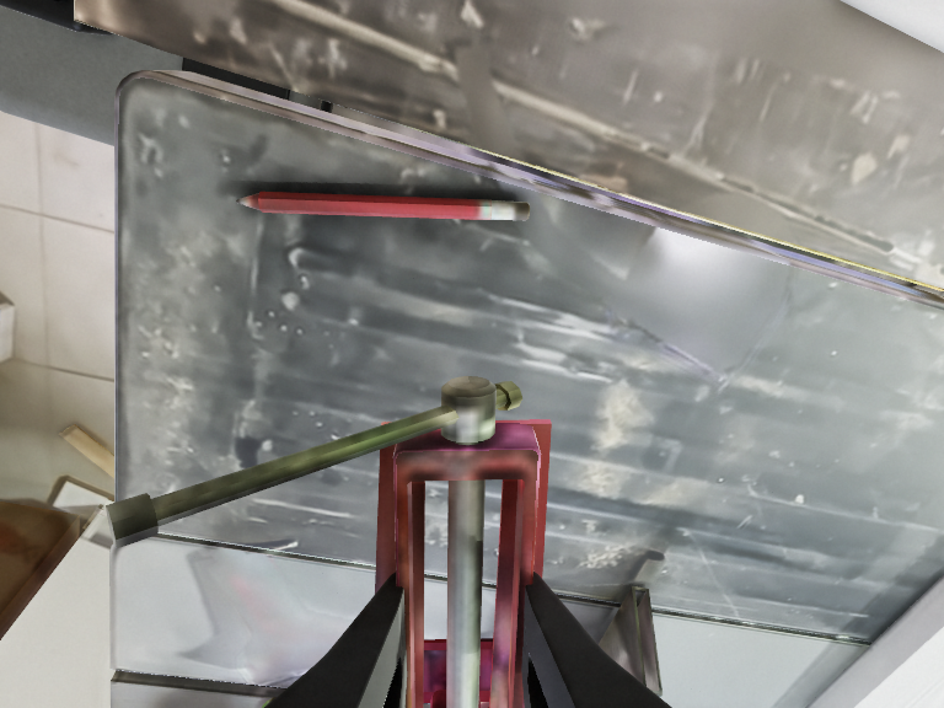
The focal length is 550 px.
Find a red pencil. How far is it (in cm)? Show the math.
Location: (479, 213)
Endpoints: (236, 200), (529, 211)
Size in pixels = √((529 - 236)² + (211 - 200)²) = 293 px
Real size ≈ 11.9 cm
Distance = focal length × real size / size in pixels = 550 × 11.9 / 293 = 22.3 cm
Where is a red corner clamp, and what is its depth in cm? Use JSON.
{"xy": [459, 429], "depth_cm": 8.9}
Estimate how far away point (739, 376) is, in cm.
28.2
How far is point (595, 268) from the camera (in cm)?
25.0
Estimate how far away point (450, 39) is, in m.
0.203
